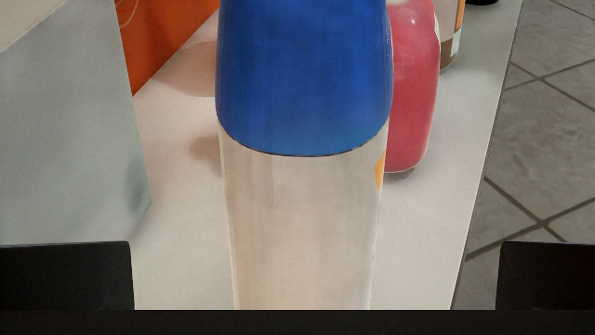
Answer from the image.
[INFO] 3D distance between point (x=46, y=19) and point (x=131, y=203): 9.1 centimetres
[INFO] depth at point (x=131, y=203): 25.1 centimetres
[INFO] distance from point (x=293, y=183) to point (x=293, y=134): 1.1 centimetres
[INFO] straight-line distance point (x=96, y=10) to point (x=223, y=104): 10.3 centimetres
[INFO] point (x=96, y=10) z distance from camera: 20.5 centimetres
[INFO] point (x=46, y=19) depth from viewpoint: 17.9 centimetres
[INFO] point (x=223, y=104) depth: 12.4 centimetres
[INFO] range to point (x=25, y=237): 18.3 centimetres
